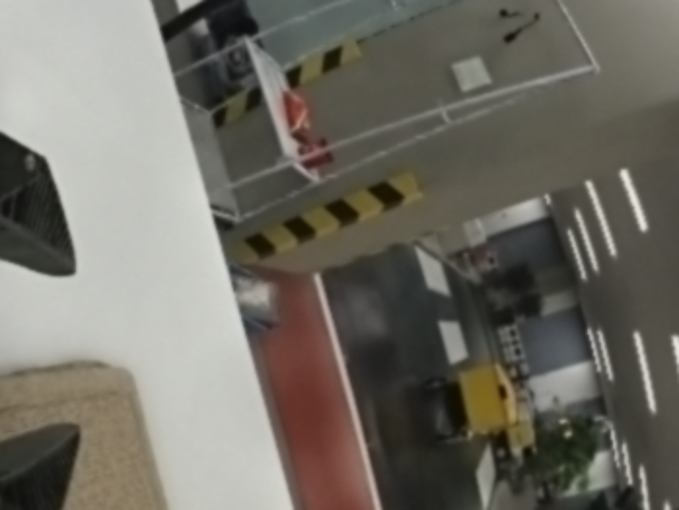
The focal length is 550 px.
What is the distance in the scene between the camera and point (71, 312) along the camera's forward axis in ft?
1.000

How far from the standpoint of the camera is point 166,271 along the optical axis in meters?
0.415

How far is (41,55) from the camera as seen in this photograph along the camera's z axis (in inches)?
14.28

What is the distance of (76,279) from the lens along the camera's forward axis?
320 millimetres

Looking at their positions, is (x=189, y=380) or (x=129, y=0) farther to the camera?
(x=129, y=0)

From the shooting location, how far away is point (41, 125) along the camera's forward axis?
1.109 feet

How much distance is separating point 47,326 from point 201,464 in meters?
0.156

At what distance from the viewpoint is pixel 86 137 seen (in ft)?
1.249

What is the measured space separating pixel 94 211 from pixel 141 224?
0.166ft

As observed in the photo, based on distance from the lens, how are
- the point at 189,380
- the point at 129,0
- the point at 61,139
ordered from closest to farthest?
the point at 61,139
the point at 189,380
the point at 129,0

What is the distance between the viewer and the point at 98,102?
0.411 meters

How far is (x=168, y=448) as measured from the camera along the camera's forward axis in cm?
34.0

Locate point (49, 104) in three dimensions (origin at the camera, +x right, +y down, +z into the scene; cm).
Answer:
(-20.2, -11.8, 35.3)

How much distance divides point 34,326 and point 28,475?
175 mm

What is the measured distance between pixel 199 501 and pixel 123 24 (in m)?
0.451

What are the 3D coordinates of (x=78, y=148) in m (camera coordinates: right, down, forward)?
(-0.185, -0.083, 0.367)
